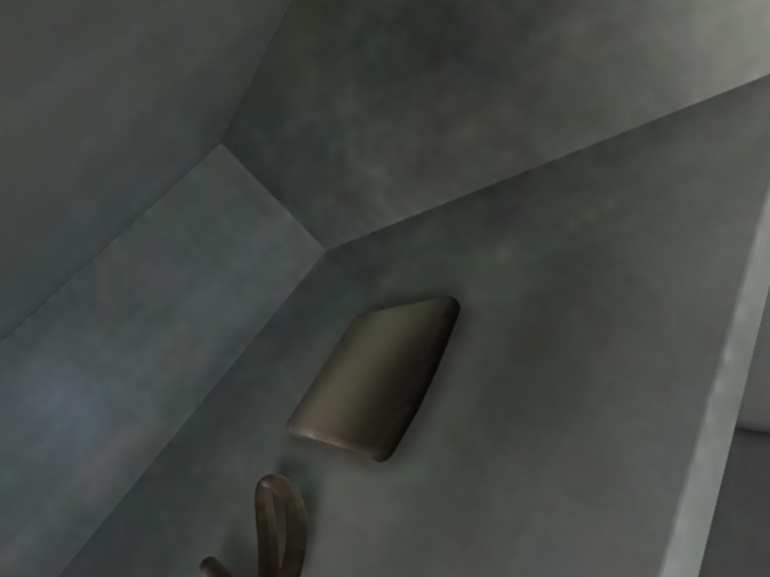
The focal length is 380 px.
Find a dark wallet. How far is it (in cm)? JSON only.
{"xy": [367, 382], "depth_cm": 19.7}
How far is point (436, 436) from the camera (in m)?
0.153
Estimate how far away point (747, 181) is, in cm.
13.3
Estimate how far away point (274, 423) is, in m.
0.264
